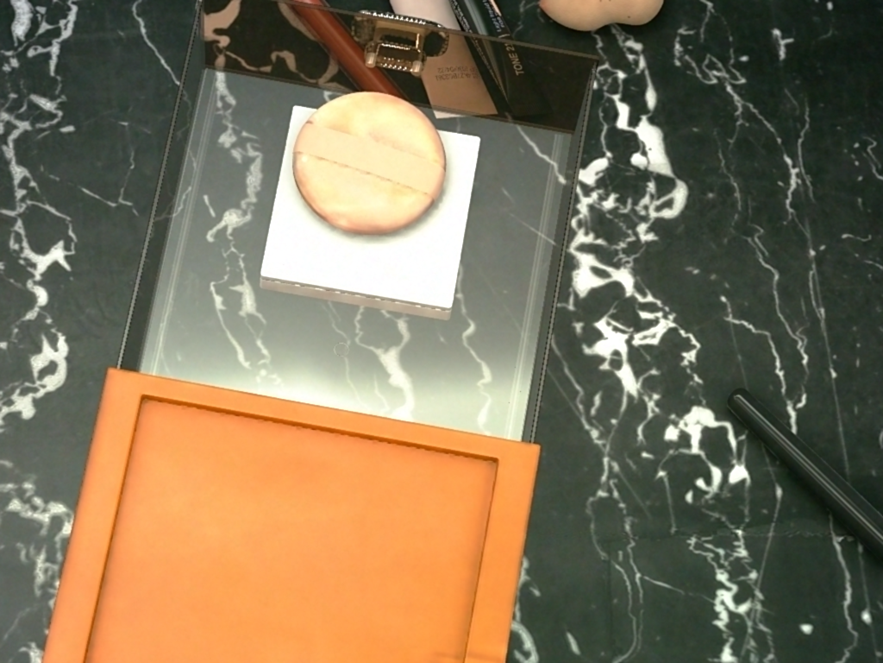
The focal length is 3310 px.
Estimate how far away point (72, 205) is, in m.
1.483
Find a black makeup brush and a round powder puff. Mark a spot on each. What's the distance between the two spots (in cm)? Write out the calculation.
Black makeup brush: pixel (785, 450), depth ≈ 144.7 cm
Round powder puff: pixel (354, 182), depth ≈ 129.9 cm
Gap across the image ≈ 21.5 cm
Depth gap = 144.7 - 129.9 = 14.8 cm
Distance = sqrt(gap across the image^2 + depth gap^2) = sqrt(21.5^2 + 14.8^2) = 26.1 cm
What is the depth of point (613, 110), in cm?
152.0
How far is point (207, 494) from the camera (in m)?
1.201
